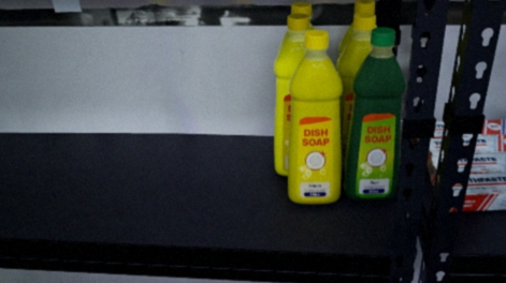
Query: the yellow bottle at (311, 158) how wide
Result: My estimate is 7.4 cm.
Query: How far is the green bottle at (378, 75) from me, looking through this camera?
Result: Its depth is about 73.7 cm.
Query: Depth reading at the yellow bottle at (311, 158)?
Result: Looks like 79.7 cm.
